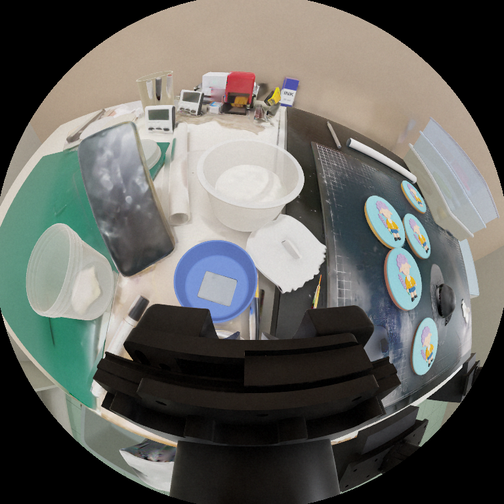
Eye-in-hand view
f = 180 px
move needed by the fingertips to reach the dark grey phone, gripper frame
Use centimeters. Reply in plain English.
The end effector reaches the dark grey phone with its fingertips after moving 13.8 cm left, 13.9 cm up and 5.0 cm forward.

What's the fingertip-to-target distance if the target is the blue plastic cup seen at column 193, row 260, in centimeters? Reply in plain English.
The gap between the jaw tips and the blue plastic cup is about 9.6 cm.

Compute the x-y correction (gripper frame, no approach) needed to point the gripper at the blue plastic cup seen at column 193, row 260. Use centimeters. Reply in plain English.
To center the blue plastic cup seen at column 193, row 260 on the tool axis, the gripper moves 6.1 cm left and 4.7 cm up.

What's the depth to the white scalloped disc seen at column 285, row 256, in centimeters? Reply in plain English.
The z-distance from the camera to the white scalloped disc seen at column 285, row 256 is 18.3 cm.

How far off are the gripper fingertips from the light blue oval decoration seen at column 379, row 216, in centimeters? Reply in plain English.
The straight-line distance between the gripper tips and the light blue oval decoration seen at column 379, row 216 is 25.0 cm.

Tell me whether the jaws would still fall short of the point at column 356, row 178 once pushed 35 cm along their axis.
No.

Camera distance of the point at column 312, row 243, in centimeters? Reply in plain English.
As far as I can tell, the point at column 312, row 243 is 19.5 cm from the camera.

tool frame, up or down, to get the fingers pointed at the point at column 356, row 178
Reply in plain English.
For pointing at the point at column 356, row 178, the required vertical shift in the gripper's frame is up.

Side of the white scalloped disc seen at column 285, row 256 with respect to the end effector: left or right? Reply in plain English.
To grasp the white scalloped disc seen at column 285, row 256, the jaws have to slide right.

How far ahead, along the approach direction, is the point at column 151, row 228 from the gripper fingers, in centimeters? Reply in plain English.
The fingertips would draw level with the point at column 151, row 228 after a forward move of 6.3 cm.

